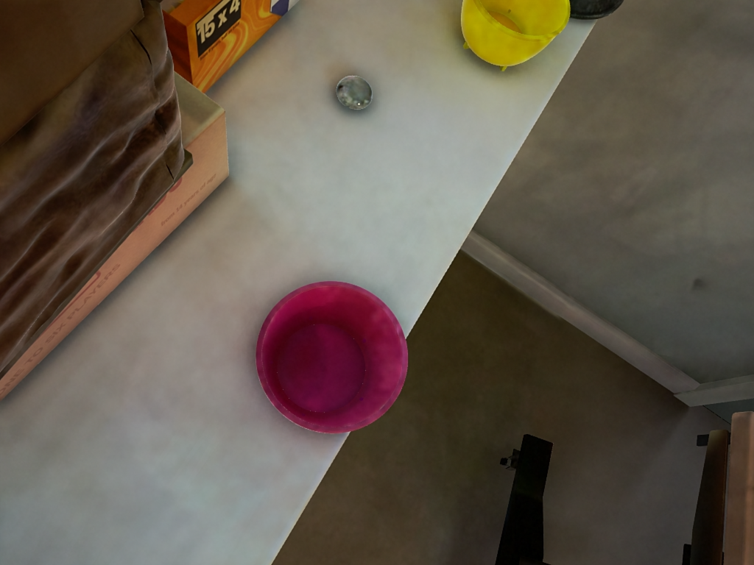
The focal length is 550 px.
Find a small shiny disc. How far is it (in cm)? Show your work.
Pixel: (347, 87)
Endpoints: (336, 92), (372, 92)
Apparent size = 372 - 336 = 36 px
Real size ~ 1.9 cm
Distance = focal length * real size / apparent size = 550 * 1.9 / 36 = 29.0 cm
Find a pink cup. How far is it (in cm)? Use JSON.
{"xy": [315, 348], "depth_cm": 23.9}
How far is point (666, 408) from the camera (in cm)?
152.9
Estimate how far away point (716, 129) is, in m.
0.864
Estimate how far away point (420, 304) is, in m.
0.261
